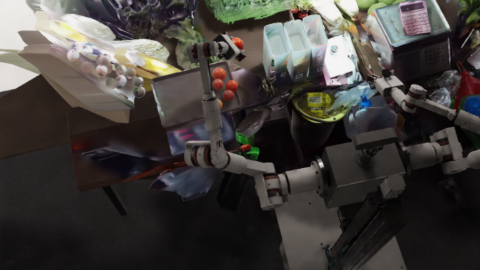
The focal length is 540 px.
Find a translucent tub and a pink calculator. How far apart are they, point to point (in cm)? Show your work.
Translucent tub: at (312, 32), depth ≈ 235.9 cm
Pink calculator: at (410, 12), depth ≈ 222.9 cm
Difference in the image plane ≈ 39.3 cm
Depth difference = 235.9 - 222.9 = 13.0 cm
Distance = √(difference in the image plane² + depth difference²) = √(39.3² + 13.0²) = 41.4 cm
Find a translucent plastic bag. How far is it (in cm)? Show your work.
Pixel: (349, 100)
Edge pixels: (331, 105), (370, 88)
Size in the image = √((370 - 331)² + (105 - 88)²) = 43 px
Actual size ≈ 18.3 cm
Depth = focal length · actual size / size in the image = 540 · 18.3 / 43 = 229.8 cm
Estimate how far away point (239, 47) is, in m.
1.973
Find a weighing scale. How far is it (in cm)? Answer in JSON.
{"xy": [405, 58], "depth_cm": 223.5}
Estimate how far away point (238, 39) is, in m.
1.979
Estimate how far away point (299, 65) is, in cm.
228.5
